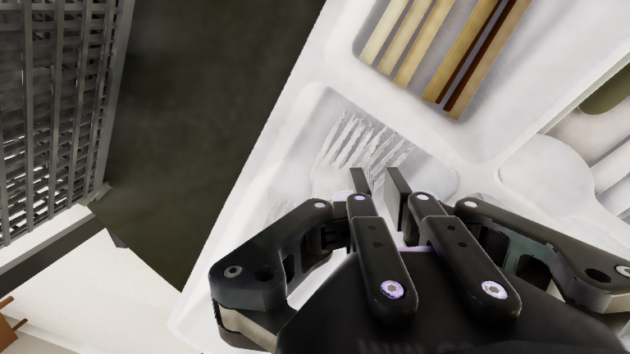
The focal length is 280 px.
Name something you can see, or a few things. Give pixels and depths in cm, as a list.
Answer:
- fork [330, 180]: 19.3 cm
- white utensil [563, 183]: 13.7 cm
- chopstick [396, 48]: 14.5 cm
- grey dishwasher cutlery basket [31, 88]: 14.2 cm

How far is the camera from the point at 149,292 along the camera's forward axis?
1.702 m

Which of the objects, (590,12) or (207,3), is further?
(207,3)

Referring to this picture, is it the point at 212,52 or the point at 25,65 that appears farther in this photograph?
the point at 212,52

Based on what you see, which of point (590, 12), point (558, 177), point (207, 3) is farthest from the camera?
point (207, 3)

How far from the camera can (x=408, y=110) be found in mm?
141

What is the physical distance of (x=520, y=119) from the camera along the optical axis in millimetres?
121

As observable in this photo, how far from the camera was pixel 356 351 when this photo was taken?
0.063m

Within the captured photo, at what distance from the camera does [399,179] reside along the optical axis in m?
0.149

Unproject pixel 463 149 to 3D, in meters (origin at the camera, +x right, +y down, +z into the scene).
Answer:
(0.072, -0.013, 0.138)

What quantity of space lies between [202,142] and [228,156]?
0.023 m

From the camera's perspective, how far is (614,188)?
141 millimetres

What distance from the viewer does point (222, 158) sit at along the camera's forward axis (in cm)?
21.7

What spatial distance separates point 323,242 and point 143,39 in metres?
0.181

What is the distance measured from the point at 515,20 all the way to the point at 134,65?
9.01 inches

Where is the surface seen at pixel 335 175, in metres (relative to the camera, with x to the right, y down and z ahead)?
(0.014, -0.001, 0.190)

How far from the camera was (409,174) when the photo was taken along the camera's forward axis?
0.182 meters

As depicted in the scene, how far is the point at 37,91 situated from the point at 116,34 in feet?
0.209
